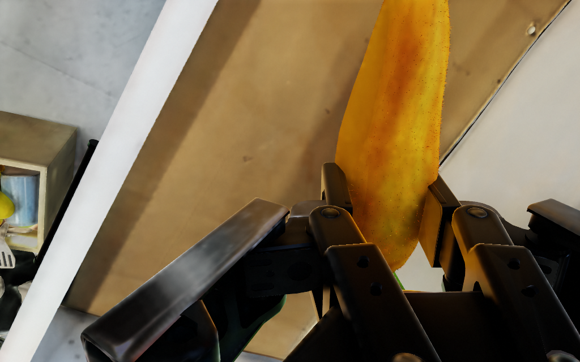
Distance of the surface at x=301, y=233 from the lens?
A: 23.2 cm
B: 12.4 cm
B
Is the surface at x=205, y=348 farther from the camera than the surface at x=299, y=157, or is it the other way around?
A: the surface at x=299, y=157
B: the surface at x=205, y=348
A
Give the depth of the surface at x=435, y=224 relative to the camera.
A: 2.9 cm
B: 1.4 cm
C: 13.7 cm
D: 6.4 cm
C
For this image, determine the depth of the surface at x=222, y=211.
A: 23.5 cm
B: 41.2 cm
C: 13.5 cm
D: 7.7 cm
A
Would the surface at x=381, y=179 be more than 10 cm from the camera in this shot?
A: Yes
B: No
A
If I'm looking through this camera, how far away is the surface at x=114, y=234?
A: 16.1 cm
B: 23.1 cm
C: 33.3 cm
B
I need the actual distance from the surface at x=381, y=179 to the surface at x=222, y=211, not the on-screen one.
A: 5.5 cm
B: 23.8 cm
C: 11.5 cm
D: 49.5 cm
C
